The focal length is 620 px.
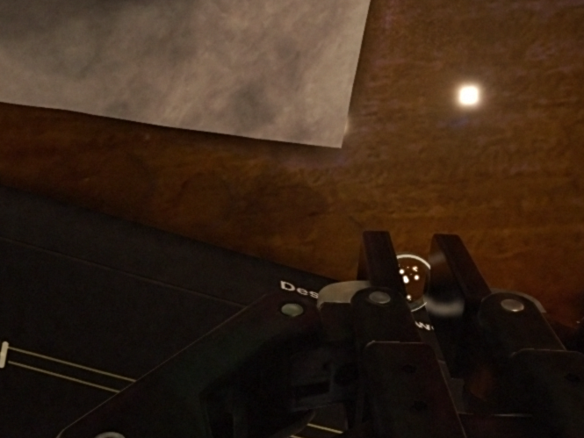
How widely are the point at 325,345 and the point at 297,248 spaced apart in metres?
0.161

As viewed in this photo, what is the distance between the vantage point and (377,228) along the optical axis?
281mm

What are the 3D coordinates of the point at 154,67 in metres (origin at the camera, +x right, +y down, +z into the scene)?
(-0.057, -0.062, 0.256)

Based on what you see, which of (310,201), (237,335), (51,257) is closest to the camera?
(237,335)

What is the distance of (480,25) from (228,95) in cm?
10.8

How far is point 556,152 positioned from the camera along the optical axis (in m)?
0.276

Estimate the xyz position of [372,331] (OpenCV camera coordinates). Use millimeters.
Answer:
(15, 21, 115)

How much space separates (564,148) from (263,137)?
0.433 ft

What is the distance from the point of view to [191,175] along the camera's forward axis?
0.272m

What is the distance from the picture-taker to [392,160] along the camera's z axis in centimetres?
27.4

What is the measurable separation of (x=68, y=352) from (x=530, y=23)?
224 millimetres

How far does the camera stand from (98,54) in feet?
0.837

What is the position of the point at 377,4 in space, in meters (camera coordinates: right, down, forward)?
(0.035, -0.087, 0.259)

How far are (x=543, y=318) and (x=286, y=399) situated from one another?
0.174 feet

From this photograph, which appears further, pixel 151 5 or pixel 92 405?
pixel 151 5

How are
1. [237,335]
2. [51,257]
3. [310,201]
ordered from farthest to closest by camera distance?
1. [310,201]
2. [51,257]
3. [237,335]

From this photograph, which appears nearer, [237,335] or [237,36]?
[237,335]

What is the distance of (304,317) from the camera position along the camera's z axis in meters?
0.119

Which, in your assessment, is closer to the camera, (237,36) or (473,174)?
(237,36)

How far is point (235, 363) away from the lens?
0.341ft

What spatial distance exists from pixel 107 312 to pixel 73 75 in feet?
0.343

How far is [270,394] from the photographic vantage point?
0.408ft

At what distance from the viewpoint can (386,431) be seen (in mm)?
85
